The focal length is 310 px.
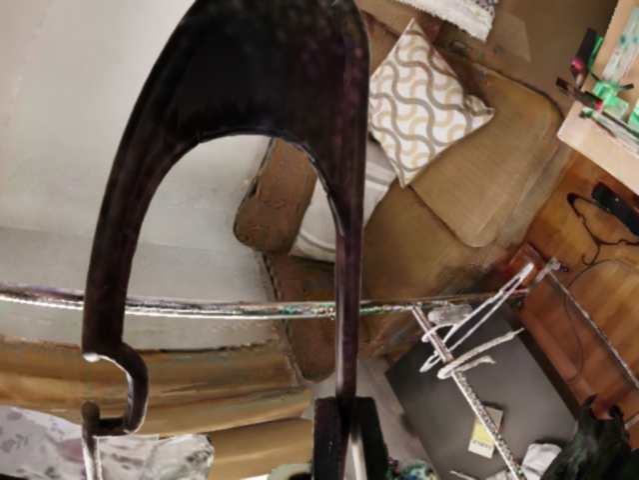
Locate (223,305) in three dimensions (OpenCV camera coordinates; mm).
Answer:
(-132, 89, 399)

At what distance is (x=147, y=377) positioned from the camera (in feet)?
0.22

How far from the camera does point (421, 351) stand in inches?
40.82

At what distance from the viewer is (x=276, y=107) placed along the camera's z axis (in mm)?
60

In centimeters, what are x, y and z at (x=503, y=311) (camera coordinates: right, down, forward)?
(57.4, 22.3, 82.0)

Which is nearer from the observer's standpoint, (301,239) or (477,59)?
(477,59)

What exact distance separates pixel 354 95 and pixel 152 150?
0.04 m

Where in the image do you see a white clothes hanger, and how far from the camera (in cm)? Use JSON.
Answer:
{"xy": [529, 266], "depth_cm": 56.7}

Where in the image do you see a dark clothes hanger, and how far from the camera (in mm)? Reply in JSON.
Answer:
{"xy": [210, 86], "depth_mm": 54}

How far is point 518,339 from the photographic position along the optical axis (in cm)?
73.7

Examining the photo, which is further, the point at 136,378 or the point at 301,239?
the point at 301,239

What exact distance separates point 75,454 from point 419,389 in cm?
109.9

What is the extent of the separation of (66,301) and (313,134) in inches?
15.41

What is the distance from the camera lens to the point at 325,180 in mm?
67

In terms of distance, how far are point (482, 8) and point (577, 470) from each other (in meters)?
1.32

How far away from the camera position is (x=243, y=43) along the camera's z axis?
0.174 ft

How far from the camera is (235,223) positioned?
1.53 meters

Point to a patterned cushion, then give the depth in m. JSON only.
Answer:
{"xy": [403, 110], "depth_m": 0.942}

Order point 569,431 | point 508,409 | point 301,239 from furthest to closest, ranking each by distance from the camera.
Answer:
1. point 301,239
2. point 508,409
3. point 569,431

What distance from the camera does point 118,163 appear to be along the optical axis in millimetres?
51

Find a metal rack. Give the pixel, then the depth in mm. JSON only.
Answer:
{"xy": [166, 310], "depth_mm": 354}
